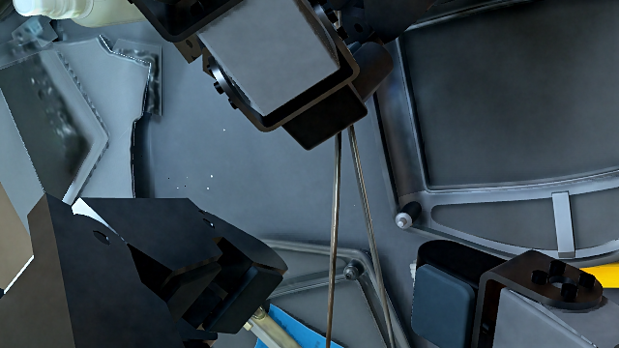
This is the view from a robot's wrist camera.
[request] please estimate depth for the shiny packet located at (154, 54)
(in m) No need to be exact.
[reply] ~0.48 meters
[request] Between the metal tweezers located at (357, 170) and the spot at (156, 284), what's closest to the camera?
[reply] The spot at (156, 284)
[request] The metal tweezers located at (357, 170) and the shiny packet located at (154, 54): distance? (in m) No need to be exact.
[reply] ~0.27 meters
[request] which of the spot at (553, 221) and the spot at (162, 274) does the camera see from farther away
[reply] The spot at (553, 221)
